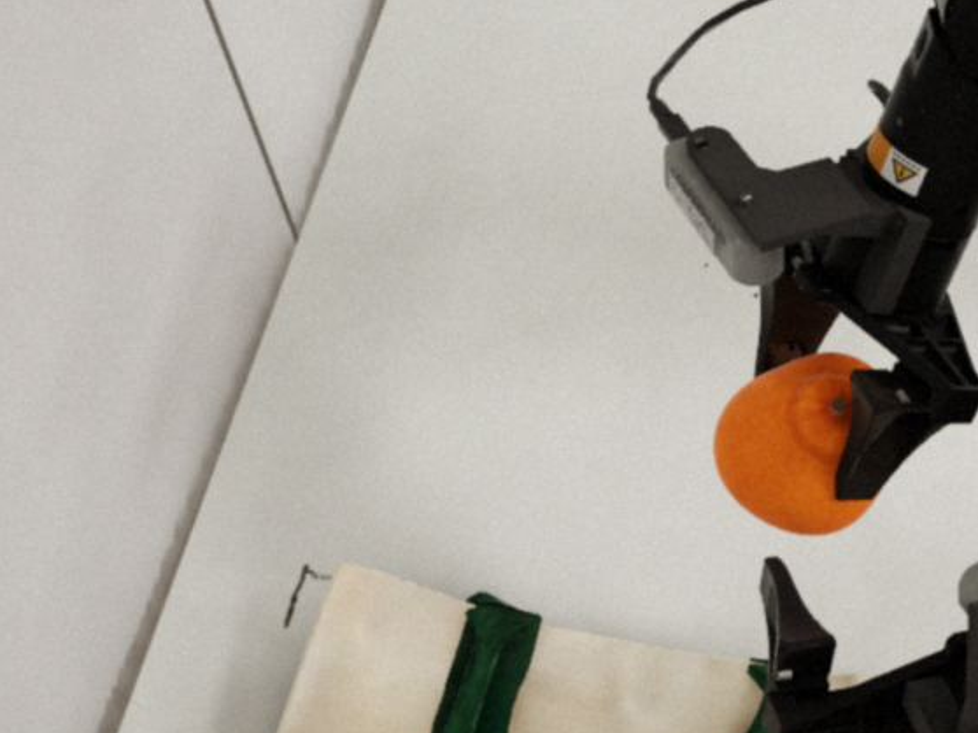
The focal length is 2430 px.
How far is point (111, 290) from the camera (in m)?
1.198
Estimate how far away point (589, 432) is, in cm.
138.4
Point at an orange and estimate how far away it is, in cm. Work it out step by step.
Pixel: (766, 425)
Opposite edges: (790, 363), (799, 534)
Size in the image = sqrt((799 - 790)^2 + (534 - 363)^2) = 171 px
True size ≈ 7.9 cm
Distance = focal length * true size / size in the image = 2430 * 7.9 / 171 = 112.3 cm
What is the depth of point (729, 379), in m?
1.400
